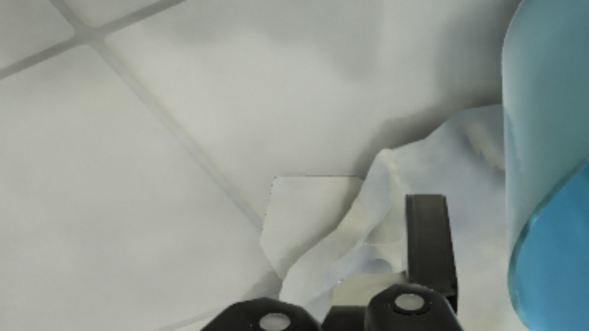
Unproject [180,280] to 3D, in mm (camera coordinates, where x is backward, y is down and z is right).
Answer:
(-277, 34, -34)

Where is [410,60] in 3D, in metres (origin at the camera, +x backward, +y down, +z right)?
(-0.218, -0.025, 0.028)

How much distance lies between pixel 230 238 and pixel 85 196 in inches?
1.67

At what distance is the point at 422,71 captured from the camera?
22.1cm

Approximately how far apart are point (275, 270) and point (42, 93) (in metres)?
0.091

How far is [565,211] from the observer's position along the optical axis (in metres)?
0.221

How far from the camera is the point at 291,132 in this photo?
23.4 centimetres

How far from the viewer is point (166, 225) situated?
0.257 m

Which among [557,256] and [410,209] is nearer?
[410,209]

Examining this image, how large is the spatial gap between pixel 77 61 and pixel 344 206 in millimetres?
84

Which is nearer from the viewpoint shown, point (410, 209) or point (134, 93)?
point (410, 209)

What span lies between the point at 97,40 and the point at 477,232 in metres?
0.113

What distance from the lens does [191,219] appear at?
256mm

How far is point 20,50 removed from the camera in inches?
8.16

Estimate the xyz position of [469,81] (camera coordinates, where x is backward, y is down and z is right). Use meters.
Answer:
(-0.225, -0.021, 0.044)

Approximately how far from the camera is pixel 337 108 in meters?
0.228

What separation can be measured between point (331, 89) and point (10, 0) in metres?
0.074

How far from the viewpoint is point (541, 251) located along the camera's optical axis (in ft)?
0.678

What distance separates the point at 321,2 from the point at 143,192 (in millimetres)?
76

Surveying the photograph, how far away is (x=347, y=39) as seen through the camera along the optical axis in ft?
0.696
